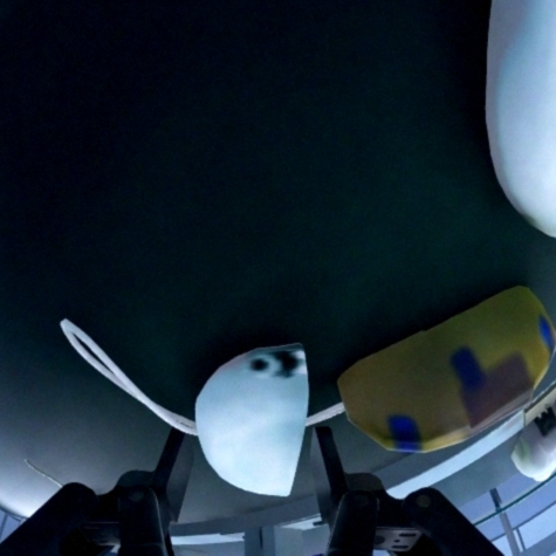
Prompt: How far ahead of the fingertips is point (x=117, y=454), measured along the gripper's pointing direction?
[A] 7.0 cm [B] 4.4 cm [C] 2.8 cm [D] 1.8 cm
Response: C

Prompt: Would you need to slide right to line up with point (x=2, y=445)?
[A] No [B] Yes
Response: A

Prompt: Work out how far left or right point (x=117, y=454) is from the claw.
[A] left 8.9 cm [B] right 8.9 cm
Response: A

